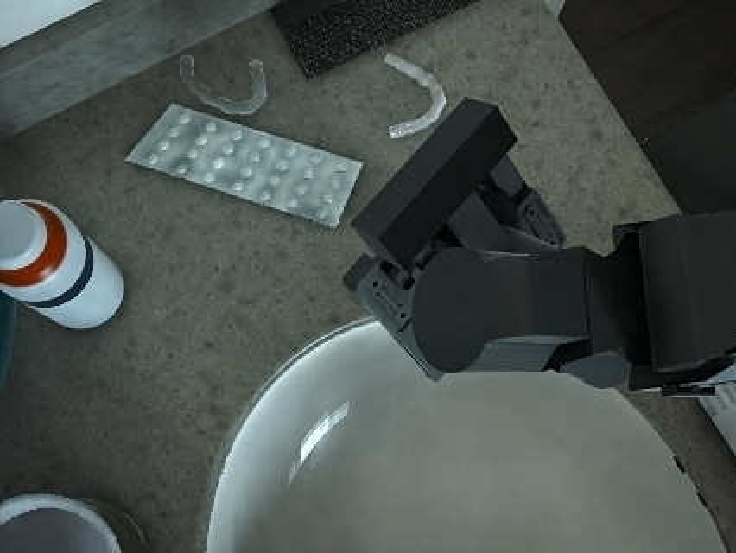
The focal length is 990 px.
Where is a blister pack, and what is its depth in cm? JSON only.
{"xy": [256, 178], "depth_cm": 69.5}
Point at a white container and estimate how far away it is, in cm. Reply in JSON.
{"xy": [87, 292], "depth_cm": 59.6}
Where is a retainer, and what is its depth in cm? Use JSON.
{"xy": [439, 102], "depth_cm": 71.3}
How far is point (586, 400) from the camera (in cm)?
74.4
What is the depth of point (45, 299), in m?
0.562
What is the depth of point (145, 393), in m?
0.661
